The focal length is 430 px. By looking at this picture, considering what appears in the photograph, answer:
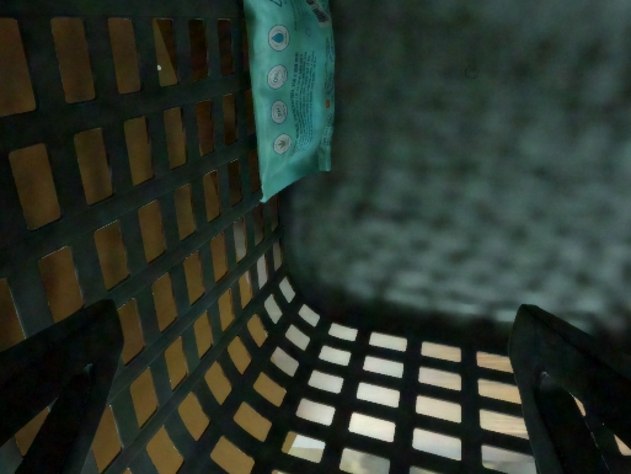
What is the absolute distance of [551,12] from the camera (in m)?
0.225

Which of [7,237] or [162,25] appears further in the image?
[162,25]

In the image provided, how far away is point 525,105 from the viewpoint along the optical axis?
0.813 ft

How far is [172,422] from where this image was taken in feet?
0.708

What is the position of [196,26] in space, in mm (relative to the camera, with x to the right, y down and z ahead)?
(-90, -157, 306)

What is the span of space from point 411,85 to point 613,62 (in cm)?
10.2

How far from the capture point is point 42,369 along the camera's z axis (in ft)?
0.245

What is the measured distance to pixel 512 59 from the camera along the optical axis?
0.239 m

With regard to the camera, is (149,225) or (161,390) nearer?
(161,390)

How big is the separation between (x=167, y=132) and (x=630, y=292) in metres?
0.325

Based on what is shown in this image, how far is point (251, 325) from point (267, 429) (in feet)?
0.315

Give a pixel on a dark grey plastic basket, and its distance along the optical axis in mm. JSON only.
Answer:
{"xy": [519, 153], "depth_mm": 260}

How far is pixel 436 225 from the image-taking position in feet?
0.966

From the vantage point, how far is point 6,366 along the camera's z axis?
0.071m

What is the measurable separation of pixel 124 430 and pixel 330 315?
17.3 centimetres

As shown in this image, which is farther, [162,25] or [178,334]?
[162,25]

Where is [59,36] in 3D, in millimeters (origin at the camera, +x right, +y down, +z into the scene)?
(-153, -120, 240)

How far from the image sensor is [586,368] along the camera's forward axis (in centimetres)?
7.9
